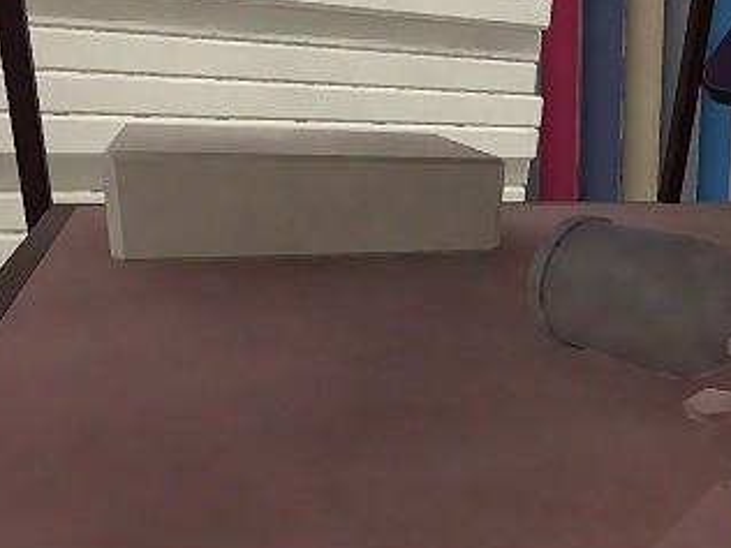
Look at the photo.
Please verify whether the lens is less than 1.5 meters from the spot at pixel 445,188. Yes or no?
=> yes
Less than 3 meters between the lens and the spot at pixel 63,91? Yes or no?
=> yes
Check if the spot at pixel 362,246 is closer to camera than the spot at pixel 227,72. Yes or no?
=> yes
